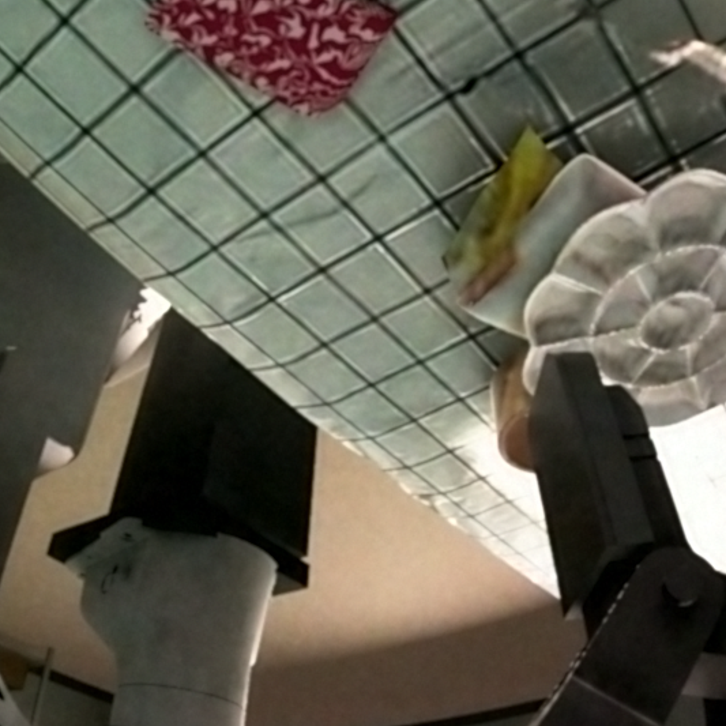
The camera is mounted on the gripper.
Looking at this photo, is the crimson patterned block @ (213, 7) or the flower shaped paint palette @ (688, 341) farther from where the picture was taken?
the flower shaped paint palette
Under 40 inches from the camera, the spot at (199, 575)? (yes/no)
yes
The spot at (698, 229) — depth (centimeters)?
about 31.0 centimeters
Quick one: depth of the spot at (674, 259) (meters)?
about 0.326 meters
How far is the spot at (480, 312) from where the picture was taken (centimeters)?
about 36.4 centimeters
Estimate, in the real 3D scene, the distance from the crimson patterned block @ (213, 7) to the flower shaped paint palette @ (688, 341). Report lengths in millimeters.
about 289 millimeters
